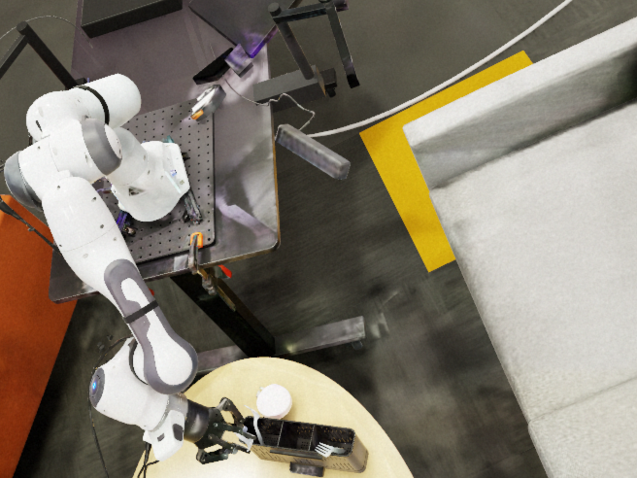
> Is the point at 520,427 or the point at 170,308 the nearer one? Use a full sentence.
Of the point at 520,427 and the point at 170,308, the shallower in depth is the point at 520,427.
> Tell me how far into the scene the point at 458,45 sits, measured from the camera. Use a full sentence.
The point at 458,45 lies at roughly 11 ft from the camera.
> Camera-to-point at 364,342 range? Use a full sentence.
Seen from the camera, the point at 364,342 lies at a depth of 9 ft.
